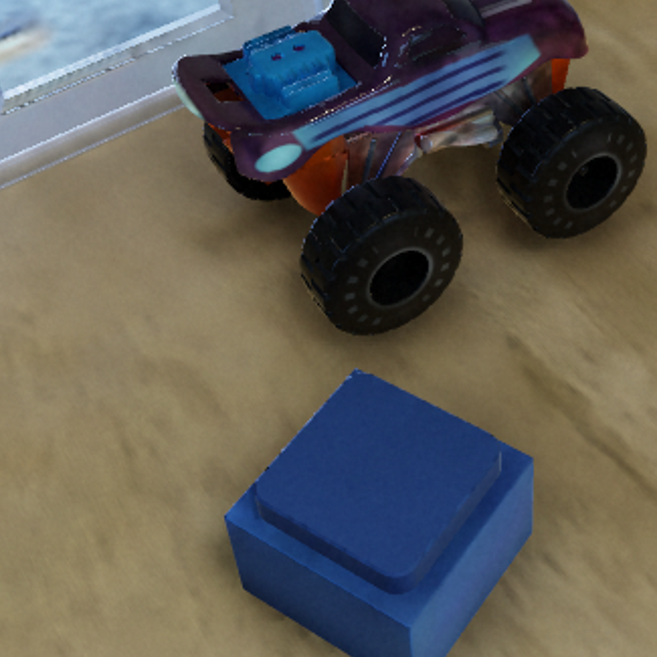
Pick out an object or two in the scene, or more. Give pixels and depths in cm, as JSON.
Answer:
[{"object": "blue building block", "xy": [362, 532], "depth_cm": 18.3}, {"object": "toy monster truck", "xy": [482, 39], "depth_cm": 22.2}]

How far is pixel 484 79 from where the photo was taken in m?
0.227

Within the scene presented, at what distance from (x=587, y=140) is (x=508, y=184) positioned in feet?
0.054

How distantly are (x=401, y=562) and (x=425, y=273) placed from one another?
65 mm

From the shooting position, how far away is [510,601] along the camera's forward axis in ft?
0.661

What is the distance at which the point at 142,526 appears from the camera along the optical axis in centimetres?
21.7

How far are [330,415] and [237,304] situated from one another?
0.055m

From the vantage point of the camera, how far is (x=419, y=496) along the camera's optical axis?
18.6 centimetres

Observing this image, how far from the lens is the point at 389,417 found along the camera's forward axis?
19.5 cm

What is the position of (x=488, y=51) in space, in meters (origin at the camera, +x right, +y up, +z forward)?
(0.027, 0.047, 0.223)

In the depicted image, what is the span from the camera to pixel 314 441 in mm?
194

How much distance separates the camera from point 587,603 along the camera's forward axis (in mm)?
200

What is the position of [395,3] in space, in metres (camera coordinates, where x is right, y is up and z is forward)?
(0.011, 0.054, 0.219)

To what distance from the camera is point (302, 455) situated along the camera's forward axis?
0.632 ft

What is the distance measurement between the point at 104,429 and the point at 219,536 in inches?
1.20
